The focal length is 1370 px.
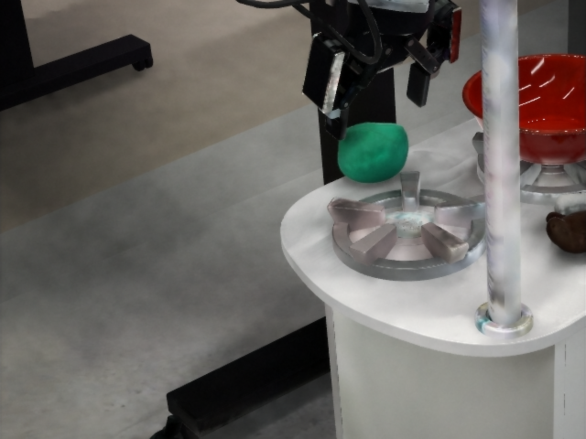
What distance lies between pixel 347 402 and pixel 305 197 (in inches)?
8.92

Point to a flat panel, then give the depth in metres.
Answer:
(335,372), 1.333 metres

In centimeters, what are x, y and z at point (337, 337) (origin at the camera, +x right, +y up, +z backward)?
(4.2, -11.2, -130.2)

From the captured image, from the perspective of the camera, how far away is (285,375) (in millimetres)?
1606

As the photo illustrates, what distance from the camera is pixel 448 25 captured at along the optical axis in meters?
1.194

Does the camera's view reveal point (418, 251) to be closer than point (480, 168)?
Yes

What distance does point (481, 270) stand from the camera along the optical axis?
110.9 cm

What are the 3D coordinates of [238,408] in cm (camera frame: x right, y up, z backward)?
(-6.3, -21.7, -157.7)

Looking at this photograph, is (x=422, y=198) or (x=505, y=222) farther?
(x=422, y=198)

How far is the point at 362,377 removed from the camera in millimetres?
1294

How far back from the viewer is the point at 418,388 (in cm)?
122.1

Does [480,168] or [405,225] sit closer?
[405,225]

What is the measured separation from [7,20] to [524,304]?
1513mm

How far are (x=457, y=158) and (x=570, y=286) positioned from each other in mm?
233

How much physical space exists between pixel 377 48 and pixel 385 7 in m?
0.032

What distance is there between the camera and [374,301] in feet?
3.552

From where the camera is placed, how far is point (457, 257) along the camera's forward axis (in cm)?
110.0

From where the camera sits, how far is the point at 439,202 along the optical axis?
1191mm
